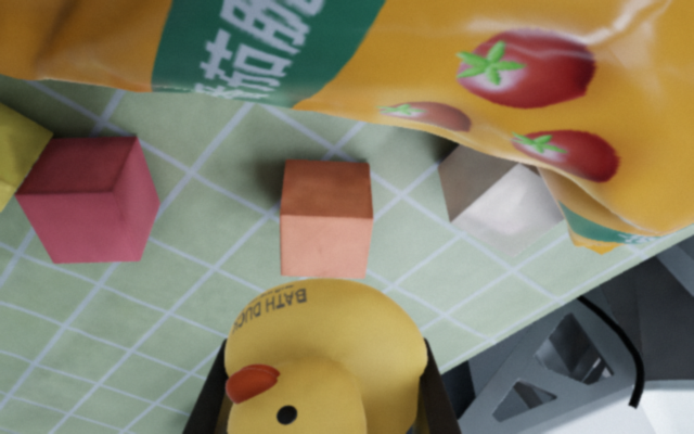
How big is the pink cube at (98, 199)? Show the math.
True span ≈ 5.4 cm
Edges: (18, 202), (158, 198)
Span in the image = √((158 - 18)² + (202 - 198)²) = 140 px
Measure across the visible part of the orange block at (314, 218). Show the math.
True span ≈ 3.5 cm
Edges: (279, 217), (372, 220)
Span in the image = √((372 - 279)² + (220 - 217)²) = 93 px
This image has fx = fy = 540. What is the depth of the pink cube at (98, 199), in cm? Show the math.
Distance from the camera = focal length × true span / span in the image = 540 × 5.4 / 140 = 20.8 cm
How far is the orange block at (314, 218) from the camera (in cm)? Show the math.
Distance from the camera = focal length × true span / span in the image = 540 × 3.5 / 93 = 20.3 cm
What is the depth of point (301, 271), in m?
0.222
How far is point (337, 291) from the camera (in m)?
0.110
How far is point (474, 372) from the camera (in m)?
1.688
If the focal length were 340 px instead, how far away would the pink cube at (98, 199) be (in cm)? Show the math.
Distance from the camera = focal length × true span / span in the image = 340 × 5.4 / 140 = 13.1 cm
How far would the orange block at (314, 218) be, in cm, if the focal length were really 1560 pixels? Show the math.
Distance from the camera = focal length × true span / span in the image = 1560 × 3.5 / 93 = 58.7 cm
